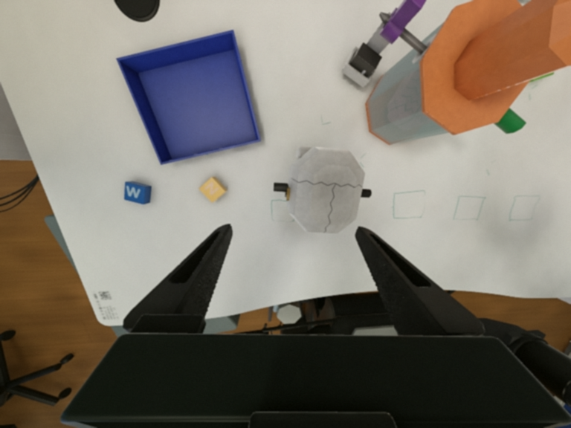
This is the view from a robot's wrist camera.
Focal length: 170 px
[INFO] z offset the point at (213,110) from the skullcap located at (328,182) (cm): 8
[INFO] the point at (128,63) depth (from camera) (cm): 21
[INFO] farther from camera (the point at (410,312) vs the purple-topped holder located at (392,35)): purple-topped holder located at (392,35)
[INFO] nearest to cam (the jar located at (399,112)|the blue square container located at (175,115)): jar
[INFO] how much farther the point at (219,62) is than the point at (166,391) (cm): 19
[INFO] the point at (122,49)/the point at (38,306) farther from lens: point at (38,306)
